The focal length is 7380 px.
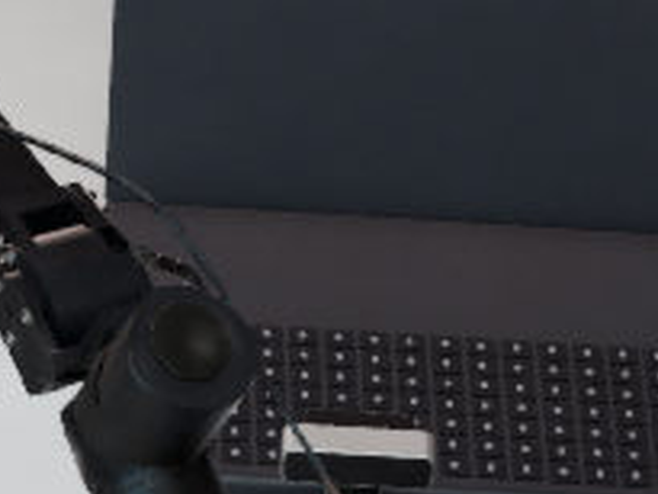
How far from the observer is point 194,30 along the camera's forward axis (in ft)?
13.115

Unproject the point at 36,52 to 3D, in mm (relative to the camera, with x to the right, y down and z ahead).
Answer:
(-165, -110, 4182)

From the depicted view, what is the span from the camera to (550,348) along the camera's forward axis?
3.937 meters

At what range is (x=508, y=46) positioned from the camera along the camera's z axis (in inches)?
157.55

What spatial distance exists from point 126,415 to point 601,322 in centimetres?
80.0

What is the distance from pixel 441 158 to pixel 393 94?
0.046m

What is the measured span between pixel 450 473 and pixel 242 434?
111 mm

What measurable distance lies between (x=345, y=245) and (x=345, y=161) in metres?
0.048

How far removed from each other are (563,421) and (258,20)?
0.957 ft

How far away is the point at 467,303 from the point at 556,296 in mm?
50

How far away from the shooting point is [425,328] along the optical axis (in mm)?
3947

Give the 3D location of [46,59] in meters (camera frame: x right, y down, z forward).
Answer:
(-0.160, -0.106, 4.178)

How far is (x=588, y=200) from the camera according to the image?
4.033 metres

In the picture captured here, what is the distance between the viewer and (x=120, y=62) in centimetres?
400.3

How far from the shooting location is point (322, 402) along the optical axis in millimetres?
3882

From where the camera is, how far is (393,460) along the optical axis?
3686mm

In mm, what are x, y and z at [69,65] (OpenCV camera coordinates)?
(-147, -102, 4174)

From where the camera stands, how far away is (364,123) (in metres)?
4.017
